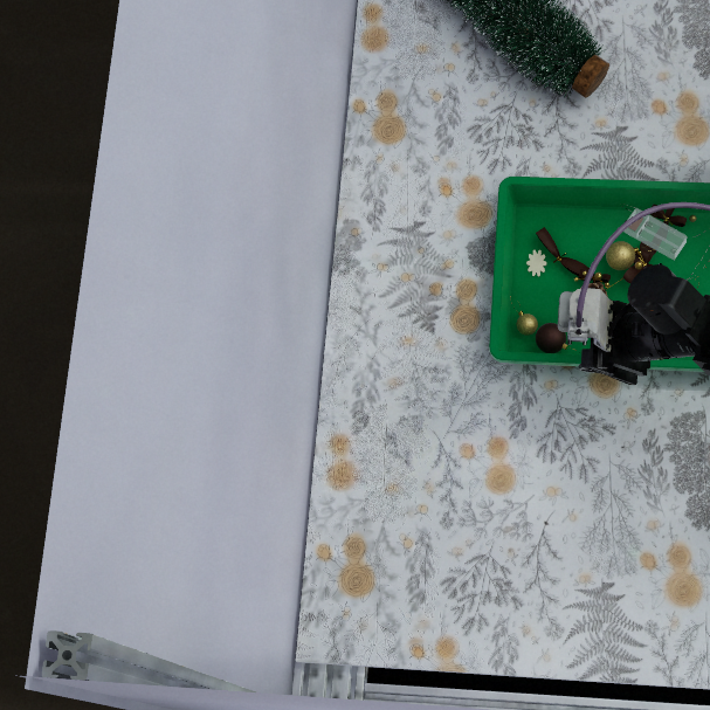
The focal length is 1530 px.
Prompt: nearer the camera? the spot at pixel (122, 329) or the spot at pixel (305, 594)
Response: spot at pixel (122, 329)

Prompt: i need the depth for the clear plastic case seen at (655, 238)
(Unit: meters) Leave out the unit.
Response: 1.96

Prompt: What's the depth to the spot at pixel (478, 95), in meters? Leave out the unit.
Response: 2.08

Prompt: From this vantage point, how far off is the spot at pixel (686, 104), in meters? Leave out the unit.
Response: 2.04

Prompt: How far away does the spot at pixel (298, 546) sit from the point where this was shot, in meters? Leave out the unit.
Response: 1.92

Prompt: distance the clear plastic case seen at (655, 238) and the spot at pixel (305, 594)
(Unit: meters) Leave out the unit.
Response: 0.64

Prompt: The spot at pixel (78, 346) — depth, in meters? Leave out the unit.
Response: 1.06

